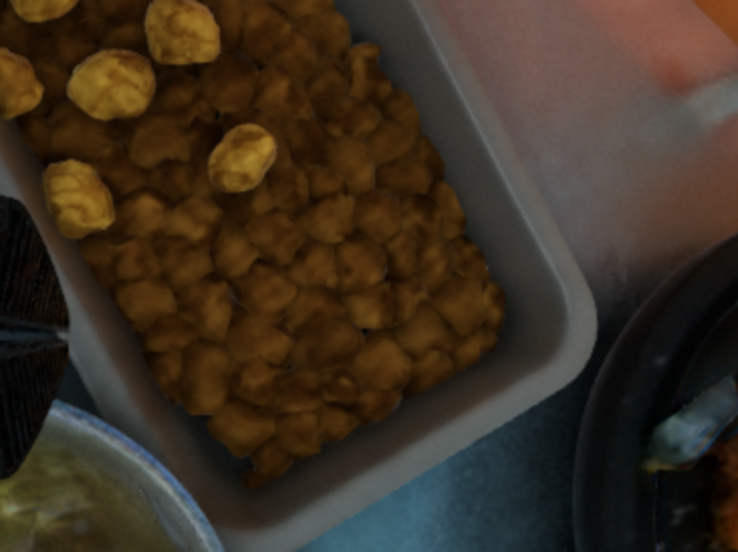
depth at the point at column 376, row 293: 12 inches
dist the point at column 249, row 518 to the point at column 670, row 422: 7 inches
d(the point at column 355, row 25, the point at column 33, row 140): 6 inches
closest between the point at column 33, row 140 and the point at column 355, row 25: The point at column 33, row 140
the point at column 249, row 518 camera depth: 11 inches
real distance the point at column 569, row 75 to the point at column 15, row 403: 13 inches
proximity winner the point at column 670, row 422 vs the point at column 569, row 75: The point at column 670, row 422
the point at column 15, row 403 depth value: 6 inches
